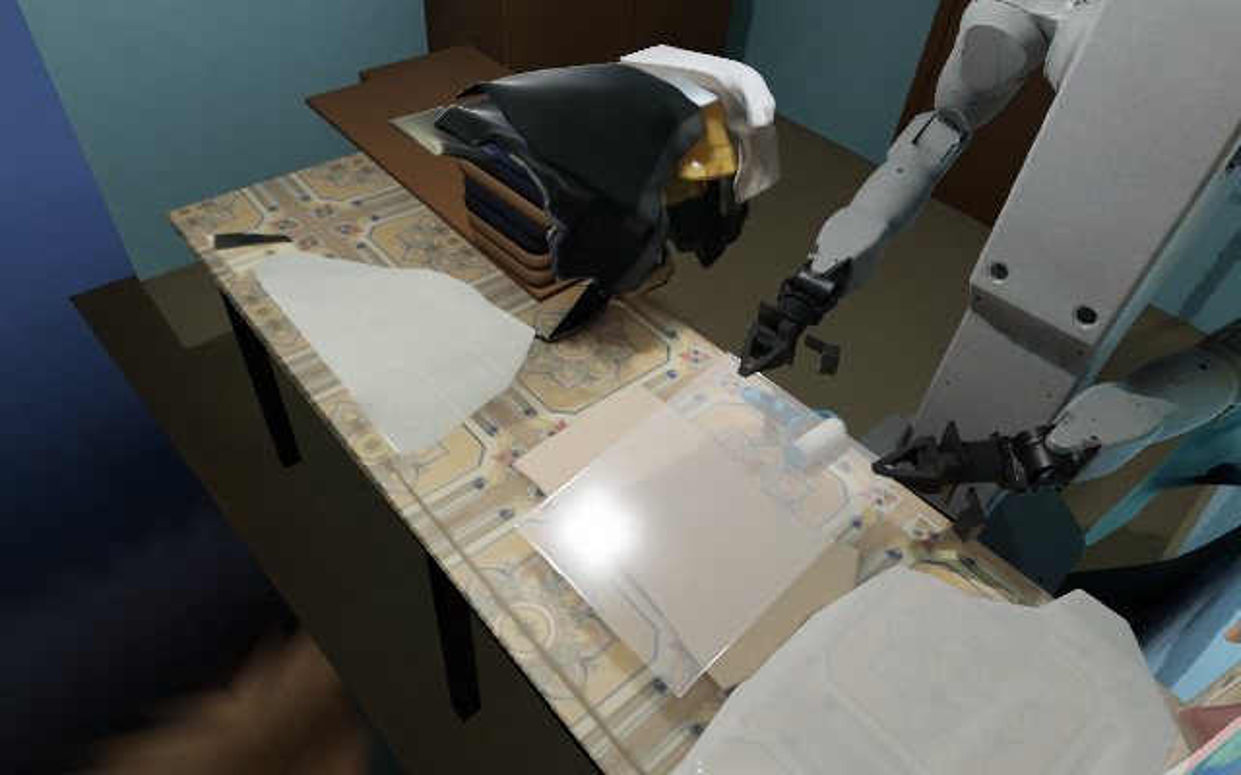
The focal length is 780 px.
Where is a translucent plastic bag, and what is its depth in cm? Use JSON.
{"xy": [353, 314], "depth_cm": 128.4}
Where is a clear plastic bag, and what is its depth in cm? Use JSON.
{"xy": [708, 520], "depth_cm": 99.3}
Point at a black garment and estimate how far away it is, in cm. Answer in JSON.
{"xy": [621, 150], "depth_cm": 113.3}
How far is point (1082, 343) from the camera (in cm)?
101.3
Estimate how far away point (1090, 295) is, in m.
0.976
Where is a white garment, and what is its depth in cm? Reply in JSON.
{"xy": [735, 80], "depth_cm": 124.1}
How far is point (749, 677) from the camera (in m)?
0.931
